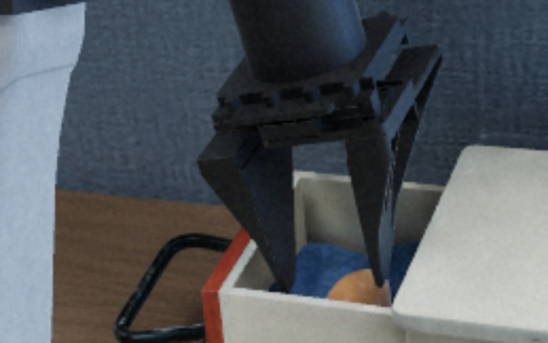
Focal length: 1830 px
3D dist the cream drawer cabinet at (544, 238) to the spot at pixel (496, 231): 2.3 centimeters.
distance camera to the spot at pixel (32, 217): 61.3 centimeters.
lens-to-spot at pixel (41, 335) distance: 62.9 centimeters.
the spot at pixel (261, 299) distance from viewpoint: 87.8 centimeters.
d(the spot at pixel (41, 335), the spot at pixel (449, 320)): 25.3 centimeters.
